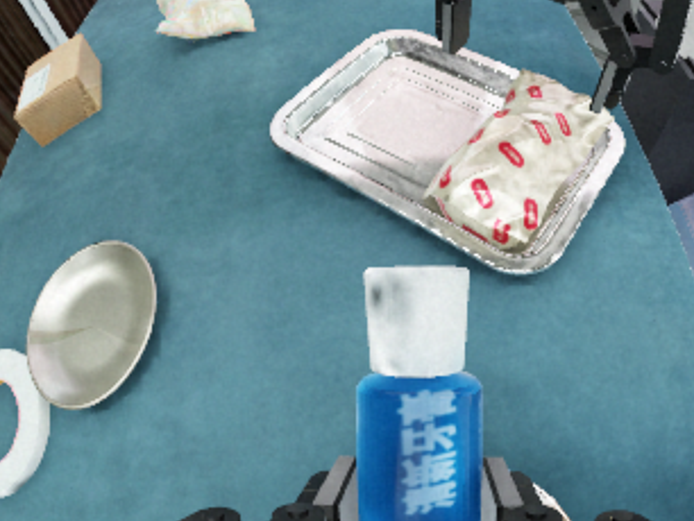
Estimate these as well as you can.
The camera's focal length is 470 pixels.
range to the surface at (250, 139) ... 40 cm.
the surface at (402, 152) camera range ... 36 cm.
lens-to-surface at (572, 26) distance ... 42 cm.
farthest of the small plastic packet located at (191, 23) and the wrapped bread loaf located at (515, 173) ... The small plastic packet.
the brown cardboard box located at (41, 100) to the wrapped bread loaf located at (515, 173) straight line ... 48 cm.
